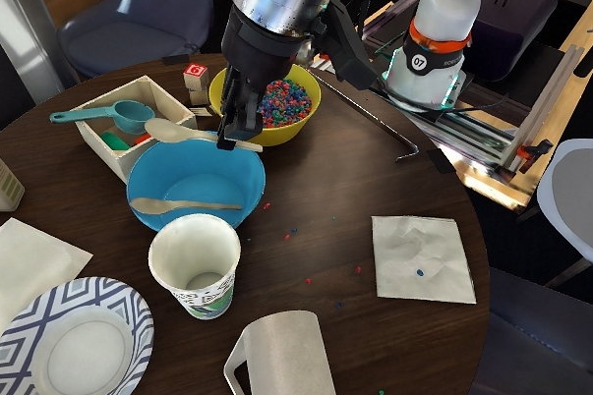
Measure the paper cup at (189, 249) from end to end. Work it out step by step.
Actual size ≈ 10.1 cm
Endpoints: (165, 226), (232, 291)
Apparent size = sqrt((232 - 165)^2 + (291 - 226)^2) = 93 px
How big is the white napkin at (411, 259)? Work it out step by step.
Actual size ≈ 12.3 cm
Endpoints: (374, 259), (466, 259)
Apparent size = 466 - 374 = 92 px
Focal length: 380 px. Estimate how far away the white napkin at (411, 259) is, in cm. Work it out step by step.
Distance = focal length * actual size / apparent size = 380 * 12.3 / 92 = 50.8 cm
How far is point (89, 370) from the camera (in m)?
0.411
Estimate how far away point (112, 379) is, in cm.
40.6
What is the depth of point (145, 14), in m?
1.991
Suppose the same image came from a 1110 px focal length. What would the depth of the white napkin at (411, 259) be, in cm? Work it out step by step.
Distance = focal length * actual size / apparent size = 1110 * 12.3 / 92 = 148.4 cm
